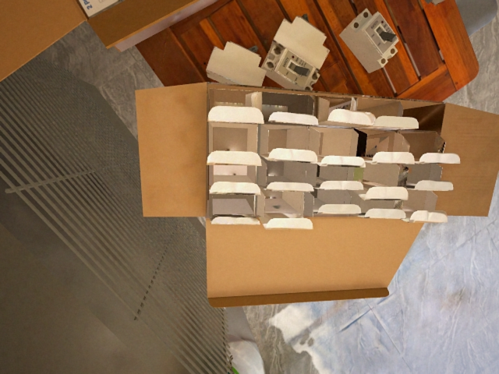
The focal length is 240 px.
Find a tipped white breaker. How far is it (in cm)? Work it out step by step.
Pixel: (223, 66)
Opposite edges: (209, 60), (258, 65)
Apparent span = sqrt((258 - 209)^2 + (65 - 60)^2) = 49 px
Real span: about 6.9 cm
Distance = focal length * real span / apparent span = 240 * 6.9 / 49 = 33.8 cm
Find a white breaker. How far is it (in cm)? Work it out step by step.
Pixel: (293, 65)
Opposite edges: (266, 55), (311, 85)
Apparent span = sqrt((311 - 266)^2 + (85 - 55)^2) = 54 px
Real span: about 7.9 cm
Distance = focal length * real span / apparent span = 240 * 7.9 / 54 = 35.1 cm
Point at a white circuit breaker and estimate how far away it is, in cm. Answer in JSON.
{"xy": [372, 36], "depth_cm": 34.5}
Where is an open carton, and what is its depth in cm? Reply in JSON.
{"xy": [236, 103], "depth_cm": 37.9}
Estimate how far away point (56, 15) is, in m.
0.25
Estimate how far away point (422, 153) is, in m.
0.36
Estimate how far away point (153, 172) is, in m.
0.28
